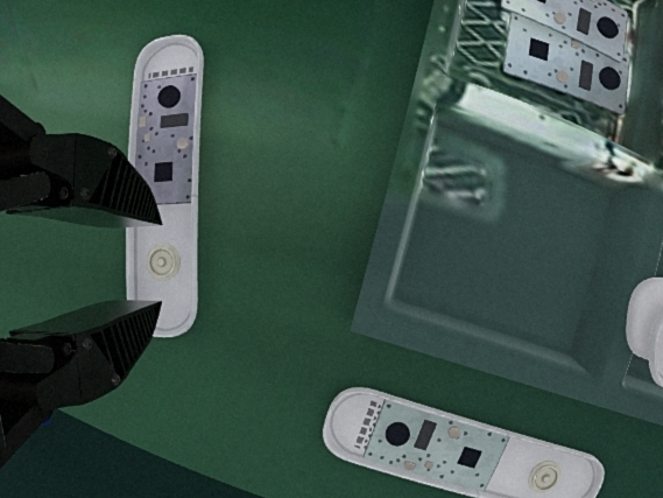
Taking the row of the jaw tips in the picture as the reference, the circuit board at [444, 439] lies below it.
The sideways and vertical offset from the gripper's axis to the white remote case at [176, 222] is 0.6 centimetres to the right and 1.9 centimetres up.
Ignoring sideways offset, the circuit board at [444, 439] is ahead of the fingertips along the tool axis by 3.0 centimetres.
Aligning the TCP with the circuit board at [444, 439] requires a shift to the right.
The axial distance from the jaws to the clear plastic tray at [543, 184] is 3.1 centimetres.
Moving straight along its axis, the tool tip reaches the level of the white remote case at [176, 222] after 3.2 centimetres.
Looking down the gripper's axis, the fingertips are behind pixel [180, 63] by 3.2 centimetres.
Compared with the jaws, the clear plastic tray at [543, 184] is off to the right.
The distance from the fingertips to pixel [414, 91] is 13.5 centimetres.
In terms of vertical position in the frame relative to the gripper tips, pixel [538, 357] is further down.
